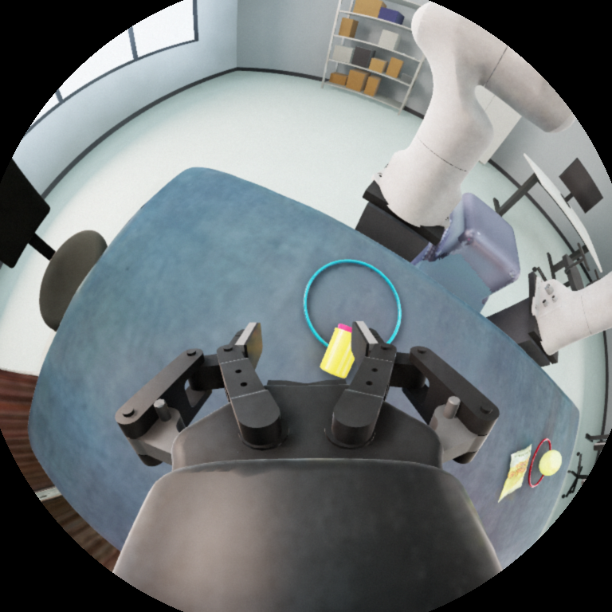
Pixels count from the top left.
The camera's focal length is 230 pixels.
1. Report the point-to-point distance between the yellow cup at column 336, row 352 and the teal ring at column 376, row 270. (Unit: inches)
6.0 inches.
2. Is the point at column 129, row 241 less than 30 inches away from where the picture was taken? Return a boolean.
True
3. Which is at a greater distance from the camera, the teal ring at column 376, row 270 or the yellow cup at column 336, row 352?
The teal ring.
4. Camera distance of the point at column 382, row 193 (inches)?
14.9 inches.
5. Which lies at the greater depth: the yellow snack bag at column 515, row 456 or the point at column 403, row 368?
The yellow snack bag at column 515, row 456.
